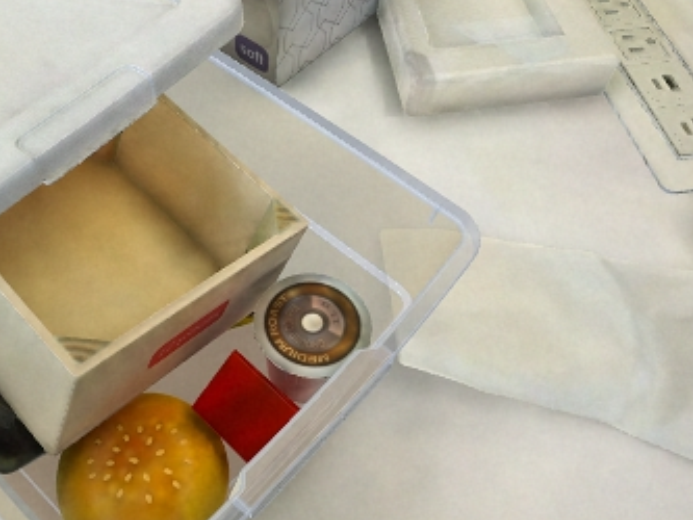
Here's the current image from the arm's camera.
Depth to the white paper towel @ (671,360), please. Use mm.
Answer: Approx. 383 mm
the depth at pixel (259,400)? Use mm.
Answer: Approx. 309 mm
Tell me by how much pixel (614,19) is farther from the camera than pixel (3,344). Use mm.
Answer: Approx. 279 mm
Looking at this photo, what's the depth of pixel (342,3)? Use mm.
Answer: Approx. 469 mm
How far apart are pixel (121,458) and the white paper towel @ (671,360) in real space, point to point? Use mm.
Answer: Approx. 261 mm
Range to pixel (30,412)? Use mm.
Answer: Approx. 264 mm
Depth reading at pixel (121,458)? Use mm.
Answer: Approx. 299 mm
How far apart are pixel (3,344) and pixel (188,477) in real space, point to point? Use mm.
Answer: Approx. 97 mm
